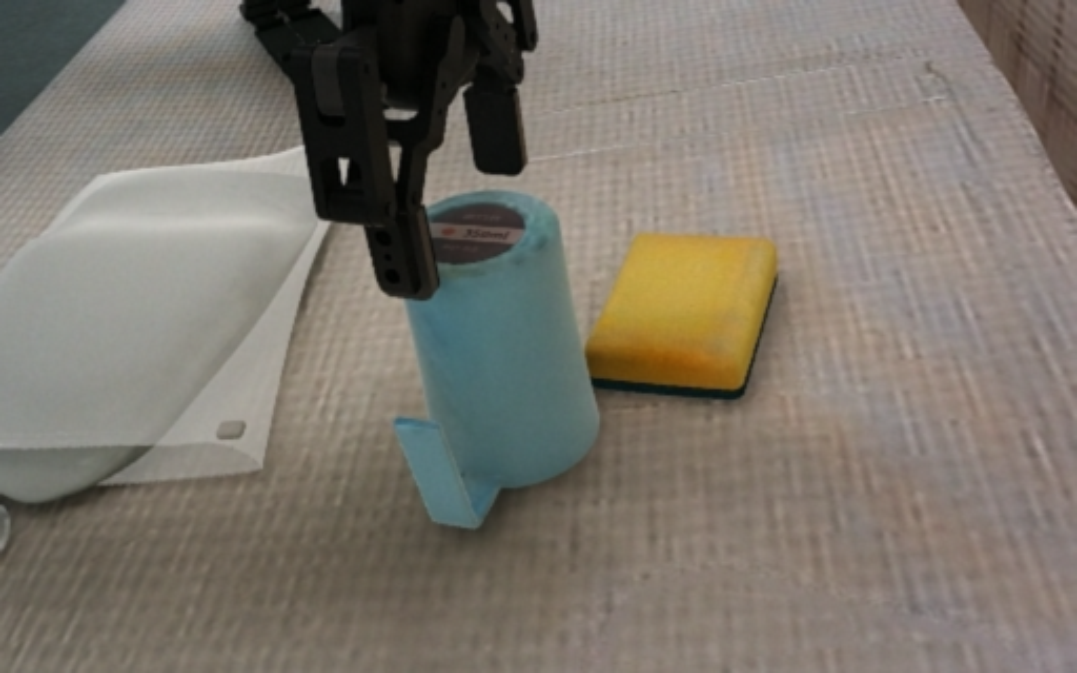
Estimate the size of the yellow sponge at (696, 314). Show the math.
Actual size ≈ 7.6 cm
Edges: (604, 308), (765, 320)
Size in the image = √((765 - 604)² + (320 - 308)²) = 161 px
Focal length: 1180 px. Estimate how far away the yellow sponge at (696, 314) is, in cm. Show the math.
Depth = focal length × actual size / size in the image = 1180 × 7.6 / 161 = 55.7 cm
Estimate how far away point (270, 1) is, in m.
0.981
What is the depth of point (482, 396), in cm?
47.6
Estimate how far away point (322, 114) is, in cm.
37.3
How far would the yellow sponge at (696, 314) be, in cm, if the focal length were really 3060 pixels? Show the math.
Depth = focal length × actual size / size in the image = 3060 × 7.6 / 161 = 144.4 cm
